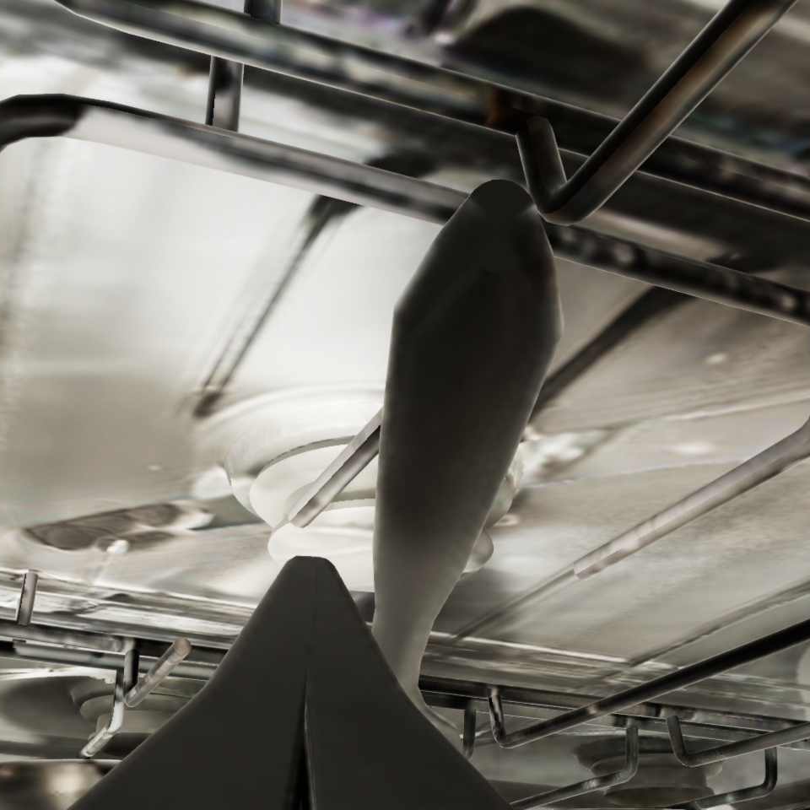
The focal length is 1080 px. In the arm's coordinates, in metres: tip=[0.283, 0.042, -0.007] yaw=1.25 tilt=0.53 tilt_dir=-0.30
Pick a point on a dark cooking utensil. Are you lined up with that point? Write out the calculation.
Dark cooking utensil: pixel (499, 305)
Going straight down, the gripper lands at: (324, 85)
Gap right in the picture: about 0.017 m
Gap up in the picture: about 0.021 m (as if seen from straight overhead; perspective puts the point's pixel below the landing spot)
Picture right, in the arm's axes = (cos(yaw), sin(yaw)) = (cos(1.25), sin(1.25)) = (0.315, 0.949)
Picture up, in the arm's axes = (-sin(yaw), cos(yaw)) = (-0.949, 0.315)
Move = gap right * picture right + gap up * picture up = 0.017 * (0.315, 0.949) + 0.021 * (-0.949, 0.315) = (-0.015, 0.023) m
Goal = tip + move = (0.283, 0.042) + (-0.015, 0.023) = (0.268, 0.065) m
Distance to move = sqrt((-0.015)^2 + 0.023^2) = 0.027 m
Lined up (within 0.02 m)? 0.027 >= 0.02, so no
